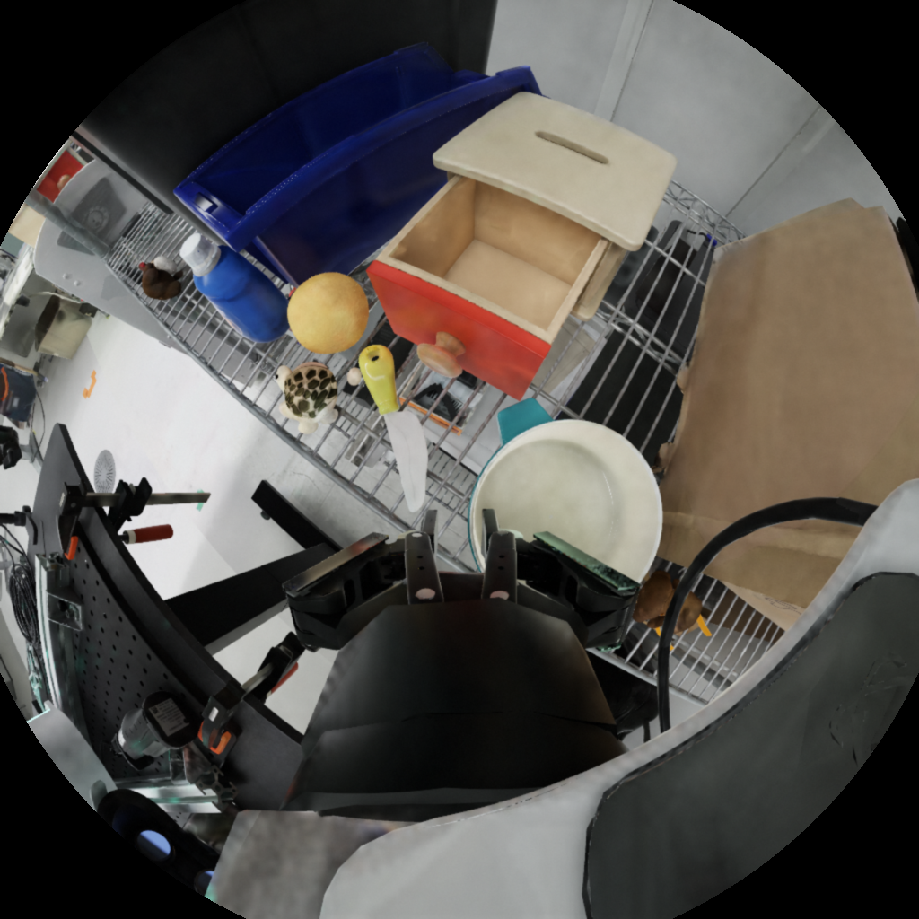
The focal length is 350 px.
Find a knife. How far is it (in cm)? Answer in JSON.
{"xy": [401, 438], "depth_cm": 25.9}
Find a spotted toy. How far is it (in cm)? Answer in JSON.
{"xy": [301, 384], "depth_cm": 23.9}
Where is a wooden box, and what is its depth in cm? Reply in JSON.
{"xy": [505, 230], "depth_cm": 24.1}
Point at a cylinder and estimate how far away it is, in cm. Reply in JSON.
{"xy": [160, 713], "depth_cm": 16.3}
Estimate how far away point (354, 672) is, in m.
0.060
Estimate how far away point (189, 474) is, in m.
1.004
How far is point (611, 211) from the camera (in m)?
0.165
